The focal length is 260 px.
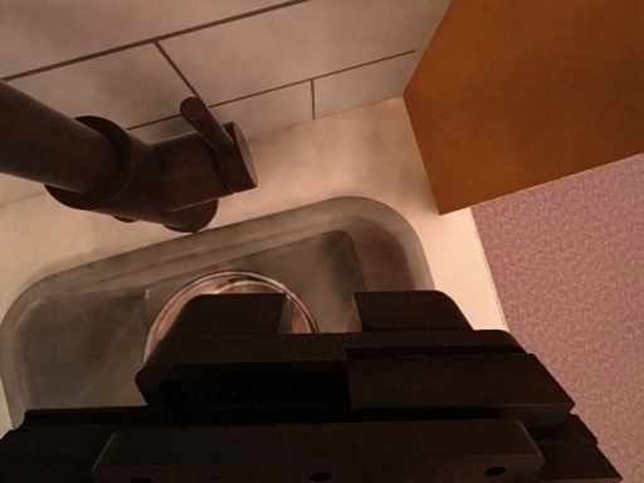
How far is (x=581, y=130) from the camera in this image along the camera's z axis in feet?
0.22

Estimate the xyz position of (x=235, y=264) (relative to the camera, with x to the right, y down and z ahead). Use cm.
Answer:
(-7.1, 1.9, 21.3)

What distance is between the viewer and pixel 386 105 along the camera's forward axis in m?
0.15

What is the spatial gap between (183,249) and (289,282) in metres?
0.09

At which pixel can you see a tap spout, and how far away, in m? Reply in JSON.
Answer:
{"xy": [52, 157], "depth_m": 0.066}

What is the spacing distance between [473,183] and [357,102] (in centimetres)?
7.9

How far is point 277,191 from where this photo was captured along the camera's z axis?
15.2 centimetres

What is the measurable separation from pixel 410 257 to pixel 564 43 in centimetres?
10.0

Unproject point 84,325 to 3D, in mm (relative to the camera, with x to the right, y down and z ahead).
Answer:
(-160, 56, 174)

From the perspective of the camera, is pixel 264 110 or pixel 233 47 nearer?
pixel 233 47

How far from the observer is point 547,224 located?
800 millimetres

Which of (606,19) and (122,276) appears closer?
(606,19)

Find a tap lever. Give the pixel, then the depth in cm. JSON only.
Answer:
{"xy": [235, 172], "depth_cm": 10.4}

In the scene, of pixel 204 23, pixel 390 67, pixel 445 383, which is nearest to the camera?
pixel 445 383

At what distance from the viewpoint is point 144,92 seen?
9.9 cm

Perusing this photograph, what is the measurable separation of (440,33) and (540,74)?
0.177 feet

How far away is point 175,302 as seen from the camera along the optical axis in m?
0.14

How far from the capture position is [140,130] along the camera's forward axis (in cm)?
11.9

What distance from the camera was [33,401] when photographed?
143 millimetres
